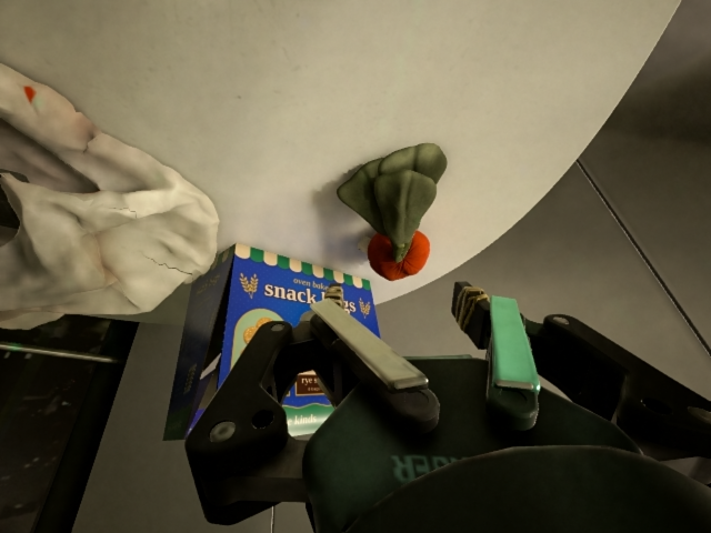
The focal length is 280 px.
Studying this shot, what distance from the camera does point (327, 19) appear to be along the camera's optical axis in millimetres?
178

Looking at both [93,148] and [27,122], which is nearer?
[27,122]

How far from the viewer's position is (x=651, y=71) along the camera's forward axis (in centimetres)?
75.7

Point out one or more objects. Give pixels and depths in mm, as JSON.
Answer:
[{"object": "green plush toy", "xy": [380, 199], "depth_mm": 274}, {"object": "white bag", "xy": [86, 210], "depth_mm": 235}]

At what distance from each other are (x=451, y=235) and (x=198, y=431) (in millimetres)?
383

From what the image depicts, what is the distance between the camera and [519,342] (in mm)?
91

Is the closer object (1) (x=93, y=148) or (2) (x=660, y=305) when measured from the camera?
(1) (x=93, y=148)

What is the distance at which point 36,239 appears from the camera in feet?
0.728

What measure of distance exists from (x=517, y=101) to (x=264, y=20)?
0.202 metres

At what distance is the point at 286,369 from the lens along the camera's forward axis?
4.49 inches

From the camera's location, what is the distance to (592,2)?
0.592 ft

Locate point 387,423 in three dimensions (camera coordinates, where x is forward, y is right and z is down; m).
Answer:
(0.073, 0.008, 0.041)

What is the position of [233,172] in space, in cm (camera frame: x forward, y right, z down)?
(27.7, -12.1, -9.4)

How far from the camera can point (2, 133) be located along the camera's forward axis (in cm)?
22.4

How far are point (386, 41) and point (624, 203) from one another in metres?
0.771

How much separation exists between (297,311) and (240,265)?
95mm

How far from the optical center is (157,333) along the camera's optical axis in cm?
134.9

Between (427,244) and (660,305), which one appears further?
(660,305)
